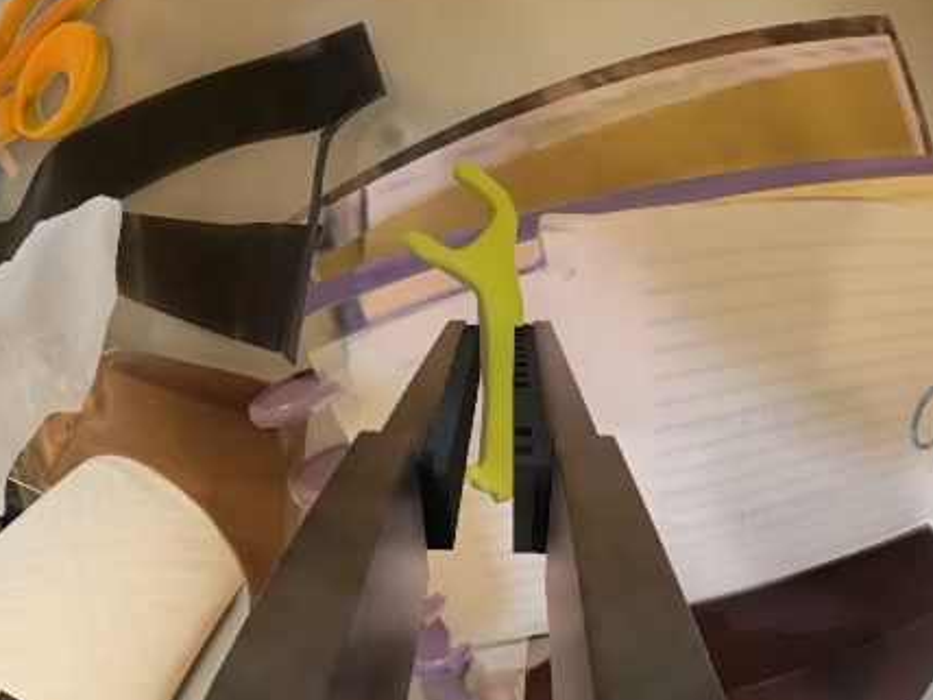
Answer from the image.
### Up-down offset from the TCP line to the orange-handled scissors at x=86, y=75, per the wrist camera?
Up 9.2 centimetres

### Follow the gripper's pointing line: does it get within 3 centimetres of the black strap at x=262, y=293? Yes or no?
No

### Could you estimate how far the black strap at x=262, y=293 is from the camera?
10.3 centimetres

### How far do the fingertips need to slide left or right to match up with the orange-handled scissors at x=86, y=75?
Left 13.1 centimetres

